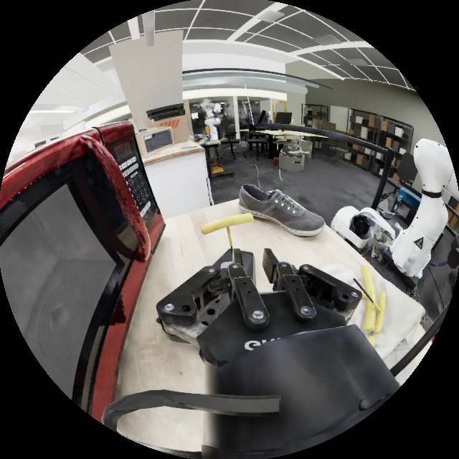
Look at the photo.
The end effector points straight at the yellow hex key at pixel (x=211, y=224) after shifting 1.8 inches left and 0.7 inches up.
The end effector points straight at the grey sneaker after shifting 3.6 inches right and 0.4 inches up.
The end effector points straight at pixel (x=95, y=181) after shifting 8.0 inches left and 3.7 inches up.
The end effector points straight at pixel (x=142, y=254) after shifting 6.6 inches left and 1.3 inches down.
The end effector points straight at pixel (x=128, y=143) after shifting 8.0 inches left and 6.4 inches up.
Measured from the camera, pixel (x=142, y=254) is 9.4 inches away.
